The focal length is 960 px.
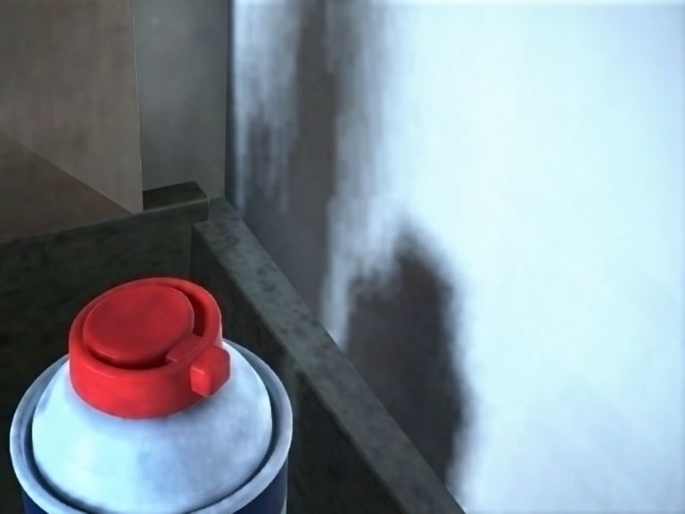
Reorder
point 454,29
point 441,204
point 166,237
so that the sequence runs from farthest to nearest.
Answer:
point 166,237
point 441,204
point 454,29

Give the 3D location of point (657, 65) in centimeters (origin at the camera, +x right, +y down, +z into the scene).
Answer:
(5.6, -3.4, 17.1)

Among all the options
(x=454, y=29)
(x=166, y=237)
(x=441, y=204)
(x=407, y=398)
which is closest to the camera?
(x=454, y=29)

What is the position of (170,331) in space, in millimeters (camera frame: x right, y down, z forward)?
(-37, 16, 206)

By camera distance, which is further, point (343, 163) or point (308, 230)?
point (308, 230)

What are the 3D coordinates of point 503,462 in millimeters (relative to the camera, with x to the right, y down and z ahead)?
(41, 52, 244)

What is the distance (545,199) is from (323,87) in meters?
0.105

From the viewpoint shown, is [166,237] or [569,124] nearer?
[569,124]

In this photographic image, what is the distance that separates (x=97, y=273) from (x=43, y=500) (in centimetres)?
17.2

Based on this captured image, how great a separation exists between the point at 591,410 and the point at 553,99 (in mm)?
67

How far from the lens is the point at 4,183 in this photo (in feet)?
1.077

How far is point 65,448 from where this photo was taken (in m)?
0.206

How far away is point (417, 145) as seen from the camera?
0.818 ft

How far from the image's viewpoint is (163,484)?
0.203 meters

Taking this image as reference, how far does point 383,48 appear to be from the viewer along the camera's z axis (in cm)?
25.5

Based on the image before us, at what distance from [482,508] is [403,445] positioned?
0.119ft

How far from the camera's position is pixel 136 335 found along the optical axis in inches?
8.06

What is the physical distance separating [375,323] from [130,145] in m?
0.117

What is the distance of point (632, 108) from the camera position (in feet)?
0.585

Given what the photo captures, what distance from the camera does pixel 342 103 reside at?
0.926ft

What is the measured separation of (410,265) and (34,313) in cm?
16.7

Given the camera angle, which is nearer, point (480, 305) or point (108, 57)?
point (480, 305)

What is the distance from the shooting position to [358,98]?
27.3 cm
